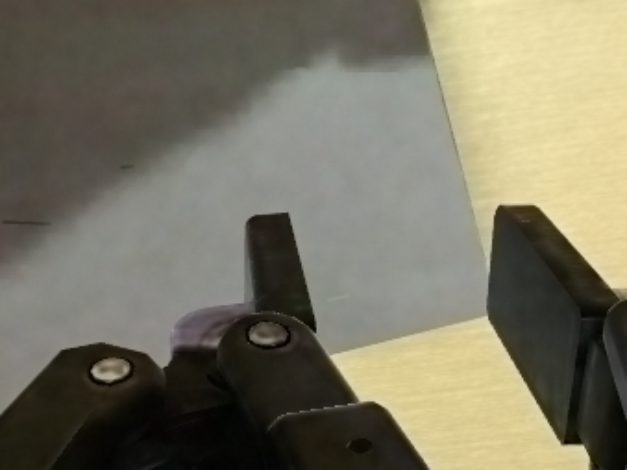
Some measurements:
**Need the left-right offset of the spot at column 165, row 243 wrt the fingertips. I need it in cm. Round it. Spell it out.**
Left four centimetres

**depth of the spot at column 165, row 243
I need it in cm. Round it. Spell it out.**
Thirty-five centimetres

